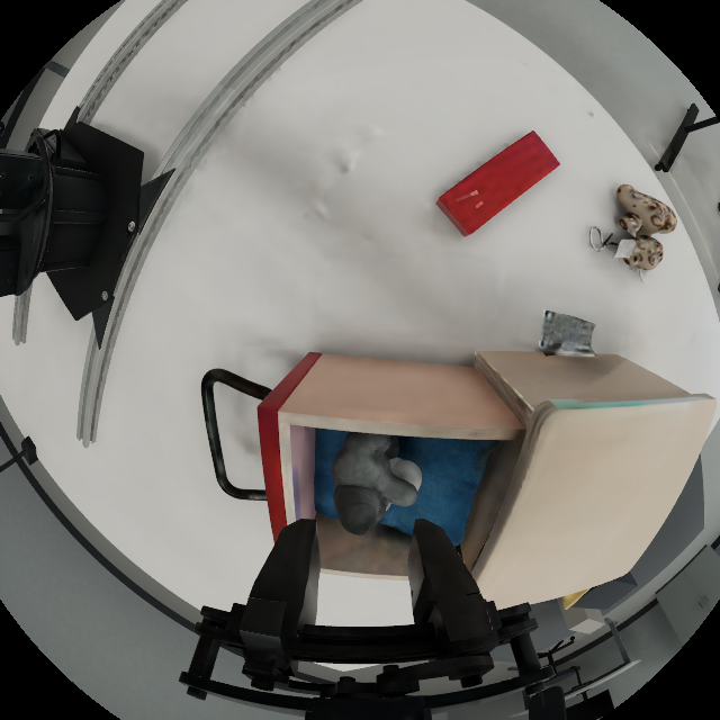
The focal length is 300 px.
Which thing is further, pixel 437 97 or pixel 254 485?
pixel 254 485

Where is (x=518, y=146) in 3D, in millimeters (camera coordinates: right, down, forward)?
(100, -135, 136)

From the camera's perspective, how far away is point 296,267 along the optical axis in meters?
0.186

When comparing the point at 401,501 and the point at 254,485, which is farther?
the point at 254,485

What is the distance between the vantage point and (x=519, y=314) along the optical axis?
18.1 cm

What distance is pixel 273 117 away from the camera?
0.156m

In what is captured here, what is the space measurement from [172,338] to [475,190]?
24.4cm

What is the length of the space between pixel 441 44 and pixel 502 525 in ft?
1.021

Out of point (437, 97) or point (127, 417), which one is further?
point (127, 417)

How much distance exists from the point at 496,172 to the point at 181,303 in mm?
240

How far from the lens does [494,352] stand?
184 mm

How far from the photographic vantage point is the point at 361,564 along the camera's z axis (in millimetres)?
152

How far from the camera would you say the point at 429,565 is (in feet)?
0.237

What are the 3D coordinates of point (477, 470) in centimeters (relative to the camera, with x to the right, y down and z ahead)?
(6.5, 6.1, 14.8)

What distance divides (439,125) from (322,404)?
190 mm

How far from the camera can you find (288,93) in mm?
149

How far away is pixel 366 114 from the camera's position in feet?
0.499

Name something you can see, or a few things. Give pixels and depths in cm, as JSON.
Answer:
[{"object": "grey plush toy", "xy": [359, 468], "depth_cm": 12.5}, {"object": "spotted plush toy", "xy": [644, 253], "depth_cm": 13.5}, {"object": "wooden cabinet", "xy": [618, 479], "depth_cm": 9.7}, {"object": "red block", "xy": [527, 161], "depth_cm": 13.8}]
